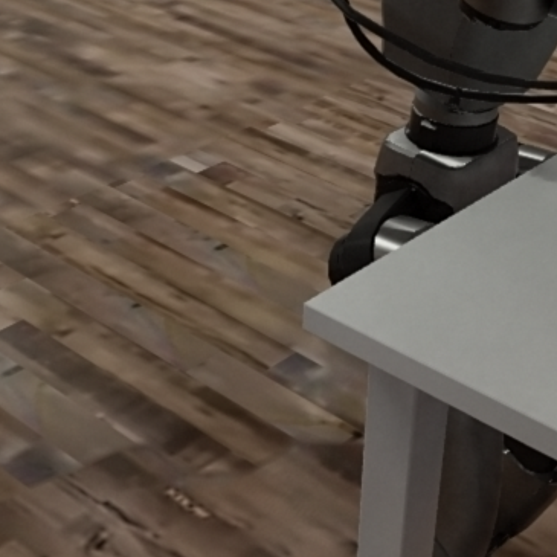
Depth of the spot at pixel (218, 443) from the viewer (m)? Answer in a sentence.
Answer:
The depth at the spot at pixel (218, 443) is 1.9 m.
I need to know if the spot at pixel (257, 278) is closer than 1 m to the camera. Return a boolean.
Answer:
false
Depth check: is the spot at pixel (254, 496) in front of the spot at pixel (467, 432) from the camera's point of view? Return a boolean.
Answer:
false
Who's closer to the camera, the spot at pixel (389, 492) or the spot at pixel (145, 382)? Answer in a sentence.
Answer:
Between the spot at pixel (389, 492) and the spot at pixel (145, 382), the one closer to the camera is the spot at pixel (389, 492).
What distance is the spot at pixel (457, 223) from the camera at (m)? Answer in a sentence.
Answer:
The camera sees the spot at pixel (457, 223) at a depth of 1.0 m.
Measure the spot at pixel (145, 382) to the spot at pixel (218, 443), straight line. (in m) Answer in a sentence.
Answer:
The vector from the spot at pixel (145, 382) to the spot at pixel (218, 443) has a length of 0.2 m.
